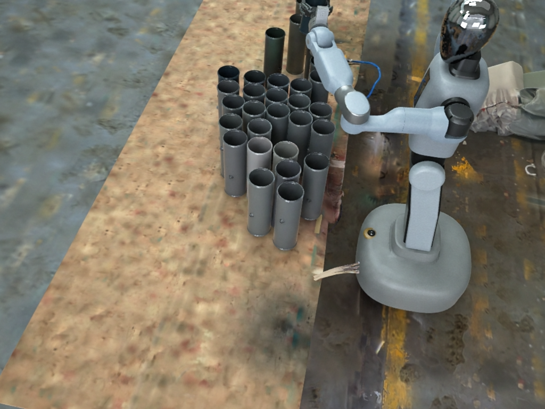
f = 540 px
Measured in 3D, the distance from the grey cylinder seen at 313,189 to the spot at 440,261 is 107 cm.
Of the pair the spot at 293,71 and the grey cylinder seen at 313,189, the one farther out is the spot at 293,71.
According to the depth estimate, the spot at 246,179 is 205 cm from the camera.
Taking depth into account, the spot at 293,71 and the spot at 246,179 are 78 cm apart.
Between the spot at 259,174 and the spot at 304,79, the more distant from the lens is the spot at 304,79.
